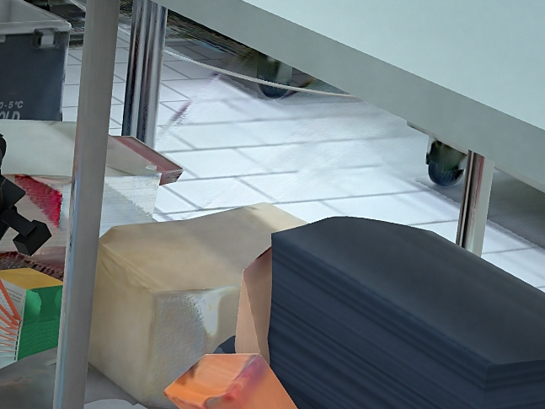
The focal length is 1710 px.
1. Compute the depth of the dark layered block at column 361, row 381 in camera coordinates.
That's 178 cm.
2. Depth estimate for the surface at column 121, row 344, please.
Around 241 cm.
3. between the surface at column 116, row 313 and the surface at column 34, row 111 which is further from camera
Looks like the surface at column 34, row 111.
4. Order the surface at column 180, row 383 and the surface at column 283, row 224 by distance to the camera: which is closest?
The surface at column 180, row 383 is closer to the camera.
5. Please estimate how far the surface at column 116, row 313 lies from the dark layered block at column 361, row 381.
71 cm
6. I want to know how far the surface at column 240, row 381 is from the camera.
Roughly 179 cm from the viewpoint.
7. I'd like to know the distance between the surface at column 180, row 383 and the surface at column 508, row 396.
Somewhere around 39 cm.
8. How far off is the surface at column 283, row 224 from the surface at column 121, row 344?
About 34 cm apart.
